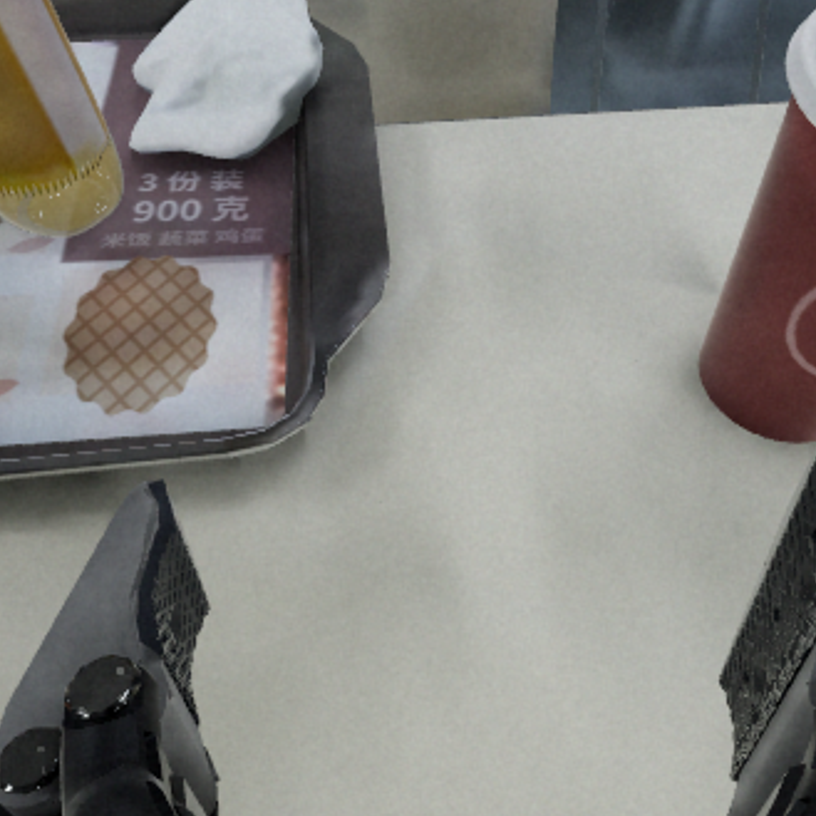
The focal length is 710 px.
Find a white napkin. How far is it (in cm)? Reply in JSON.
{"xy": [221, 102], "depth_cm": 31.6}
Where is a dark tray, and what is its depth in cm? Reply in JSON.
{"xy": [338, 286], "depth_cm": 27.4}
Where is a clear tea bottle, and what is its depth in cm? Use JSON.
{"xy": [45, 135], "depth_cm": 26.0}
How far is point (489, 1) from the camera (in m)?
0.60
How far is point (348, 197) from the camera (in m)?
0.30
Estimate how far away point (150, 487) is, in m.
0.12
